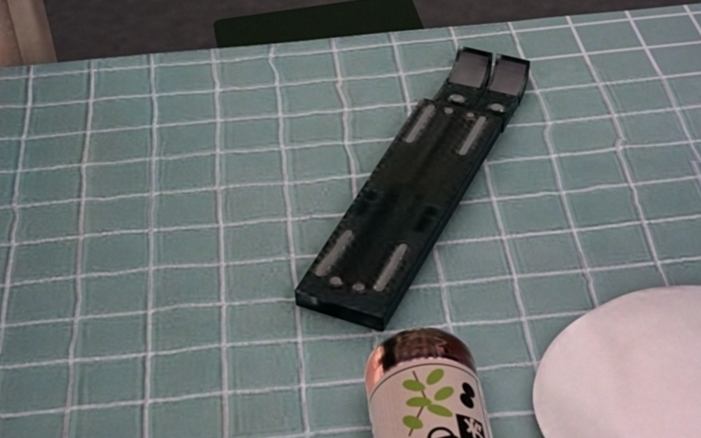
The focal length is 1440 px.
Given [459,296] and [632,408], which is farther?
[459,296]

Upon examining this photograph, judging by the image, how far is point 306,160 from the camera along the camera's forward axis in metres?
1.01

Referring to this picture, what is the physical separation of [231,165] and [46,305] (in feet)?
0.56

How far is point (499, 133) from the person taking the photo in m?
1.01

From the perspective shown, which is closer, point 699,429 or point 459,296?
point 699,429

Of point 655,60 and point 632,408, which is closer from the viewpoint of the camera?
point 632,408

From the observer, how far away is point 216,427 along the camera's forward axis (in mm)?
827

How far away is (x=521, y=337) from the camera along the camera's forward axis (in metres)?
0.87

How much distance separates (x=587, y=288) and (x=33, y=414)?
346 millimetres

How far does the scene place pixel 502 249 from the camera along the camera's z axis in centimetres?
93.2

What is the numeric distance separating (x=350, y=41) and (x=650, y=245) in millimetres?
311

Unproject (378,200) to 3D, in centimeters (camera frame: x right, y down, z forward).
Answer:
(1.8, -1.3, 95.1)

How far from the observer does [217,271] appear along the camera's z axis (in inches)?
36.46

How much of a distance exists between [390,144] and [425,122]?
0.096 ft

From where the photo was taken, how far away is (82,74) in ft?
3.60

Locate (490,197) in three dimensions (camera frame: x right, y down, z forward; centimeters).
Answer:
(9.4, -1.4, 97.1)

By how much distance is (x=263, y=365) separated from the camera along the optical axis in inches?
33.82
